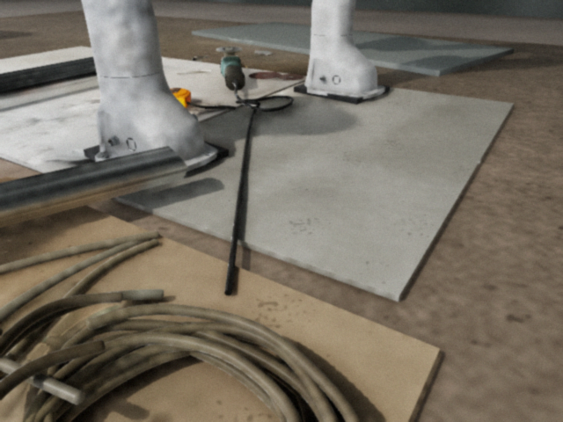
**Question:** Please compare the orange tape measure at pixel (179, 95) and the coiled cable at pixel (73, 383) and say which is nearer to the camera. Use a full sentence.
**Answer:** Of the orange tape measure at pixel (179, 95) and the coiled cable at pixel (73, 383), the lower depth value goes to the coiled cable.

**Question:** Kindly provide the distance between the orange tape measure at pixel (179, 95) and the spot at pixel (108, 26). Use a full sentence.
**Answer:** distance from the orange tape measure at pixel (179, 95) to the spot at pixel (108, 26) is roughly 398 mm

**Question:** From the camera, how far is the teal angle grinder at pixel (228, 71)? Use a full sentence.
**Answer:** The distance between the lens and the teal angle grinder at pixel (228, 71) is 1234 mm.

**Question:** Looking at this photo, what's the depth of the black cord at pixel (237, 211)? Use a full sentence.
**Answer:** The image puts the black cord at pixel (237, 211) at a depth of 617 mm.

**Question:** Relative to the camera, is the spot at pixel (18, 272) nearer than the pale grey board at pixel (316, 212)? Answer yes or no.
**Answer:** yes

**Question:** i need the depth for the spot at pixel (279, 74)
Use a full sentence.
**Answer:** From the viewpoint of this photo, the spot at pixel (279, 74) is 1414 mm away.

